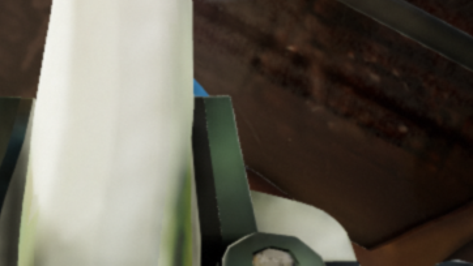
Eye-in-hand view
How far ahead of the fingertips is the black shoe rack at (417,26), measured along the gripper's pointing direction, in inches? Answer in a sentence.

Along the tool axis, the black shoe rack sits beyond the tool tip by 10.0 in.

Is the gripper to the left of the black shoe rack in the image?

yes

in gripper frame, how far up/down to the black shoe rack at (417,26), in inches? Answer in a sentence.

For the arm to point straight at the black shoe rack at (417,26), its up/down shift in the gripper's own frame is 3.5 in down.

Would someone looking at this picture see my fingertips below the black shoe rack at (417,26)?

Yes.

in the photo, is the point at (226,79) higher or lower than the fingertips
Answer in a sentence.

The point at (226,79) is higher in the photo.

